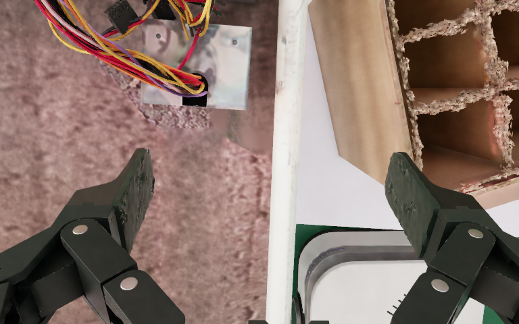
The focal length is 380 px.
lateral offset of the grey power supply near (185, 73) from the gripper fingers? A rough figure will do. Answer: 6 centimetres left.
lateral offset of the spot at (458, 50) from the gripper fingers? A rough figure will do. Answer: 22 centimetres right.
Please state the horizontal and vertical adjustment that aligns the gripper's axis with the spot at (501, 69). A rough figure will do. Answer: 24 centimetres right, 3 centimetres down.
